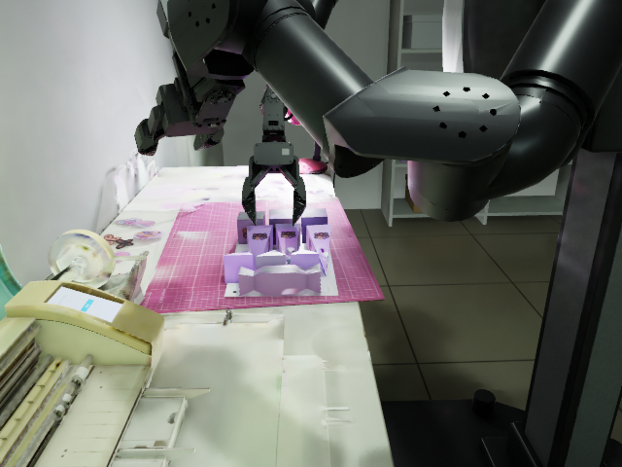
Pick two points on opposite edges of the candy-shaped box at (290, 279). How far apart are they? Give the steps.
Real span ≈ 15.0 cm
Endpoints: (239, 281), (320, 278)
Span in pixels = √((320 - 239)² + (281 - 278)²) = 81 px
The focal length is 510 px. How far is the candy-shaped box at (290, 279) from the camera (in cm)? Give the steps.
Depth = focal length · real span / span in pixels = 510 · 15.0 / 81 = 94.4 cm
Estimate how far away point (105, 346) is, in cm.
70.2
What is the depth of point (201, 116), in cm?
61.0
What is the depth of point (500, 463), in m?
1.11
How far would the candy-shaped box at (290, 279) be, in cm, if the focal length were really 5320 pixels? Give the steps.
Depth = focal length · real span / span in pixels = 5320 · 15.0 / 81 = 985.2 cm
